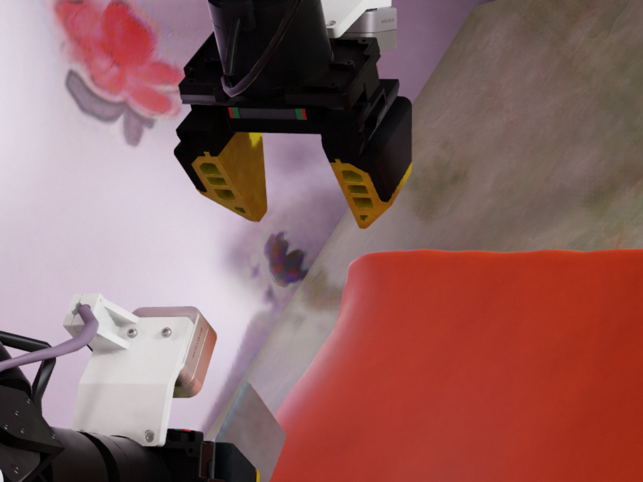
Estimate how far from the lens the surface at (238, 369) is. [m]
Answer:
1.5 metres.
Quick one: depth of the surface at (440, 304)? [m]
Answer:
1.3 metres.
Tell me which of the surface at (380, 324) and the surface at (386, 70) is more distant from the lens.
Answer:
The surface at (386, 70).
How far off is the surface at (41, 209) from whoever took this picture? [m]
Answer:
1.5 metres.
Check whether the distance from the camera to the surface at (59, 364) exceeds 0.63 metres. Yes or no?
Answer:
Yes.
